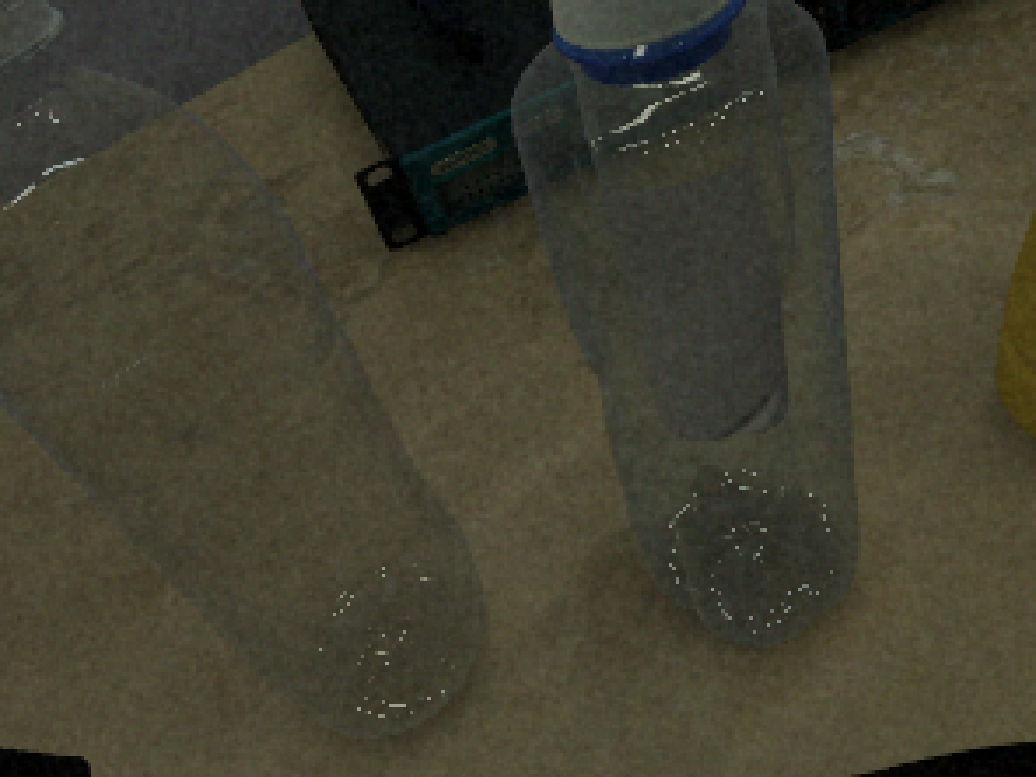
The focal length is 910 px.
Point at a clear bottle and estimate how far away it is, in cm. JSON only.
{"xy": [85, 215], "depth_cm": 14.4}
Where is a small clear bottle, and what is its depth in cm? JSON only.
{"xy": [656, 274], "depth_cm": 15.8}
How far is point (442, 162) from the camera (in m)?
0.390
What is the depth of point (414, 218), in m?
0.407
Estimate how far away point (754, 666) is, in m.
0.228
